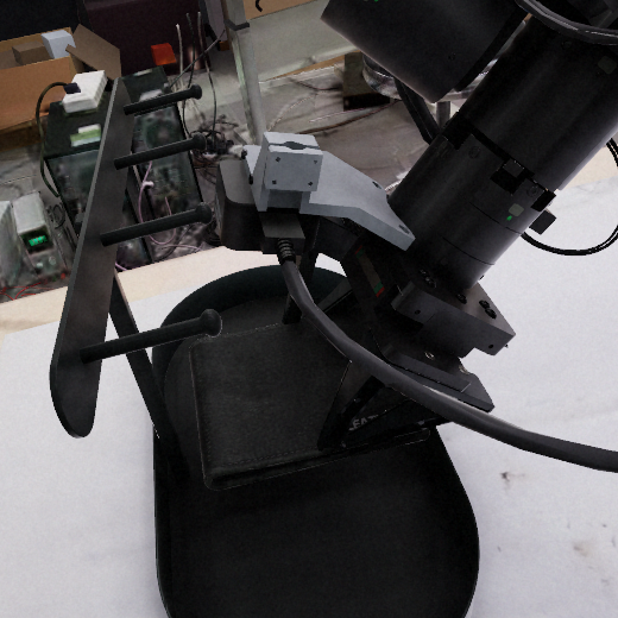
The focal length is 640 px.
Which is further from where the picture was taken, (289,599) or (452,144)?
(289,599)

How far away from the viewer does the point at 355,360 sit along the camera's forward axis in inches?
7.86

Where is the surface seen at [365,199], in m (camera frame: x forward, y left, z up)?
(0.271, -0.024, 0.046)

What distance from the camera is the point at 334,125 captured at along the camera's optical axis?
2180 mm

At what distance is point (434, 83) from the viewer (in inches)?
9.99

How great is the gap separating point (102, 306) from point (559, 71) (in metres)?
0.19

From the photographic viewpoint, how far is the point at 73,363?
17.5 cm

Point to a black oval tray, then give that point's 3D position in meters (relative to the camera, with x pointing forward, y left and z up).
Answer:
(330, 601), at (0.306, -0.010, -0.141)

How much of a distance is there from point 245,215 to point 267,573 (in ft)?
0.60

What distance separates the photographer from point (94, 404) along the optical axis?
18.3 centimetres

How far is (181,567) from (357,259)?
18.3 cm

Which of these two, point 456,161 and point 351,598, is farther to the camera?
point 351,598

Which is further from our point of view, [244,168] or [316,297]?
[316,297]

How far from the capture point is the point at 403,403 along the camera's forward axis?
0.30m

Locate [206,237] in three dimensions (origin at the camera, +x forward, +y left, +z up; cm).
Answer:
(171.7, 27.8, 19.4)

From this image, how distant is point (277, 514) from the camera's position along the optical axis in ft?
1.13

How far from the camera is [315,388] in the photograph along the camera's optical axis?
0.33 m

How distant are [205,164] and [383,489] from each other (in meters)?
1.85
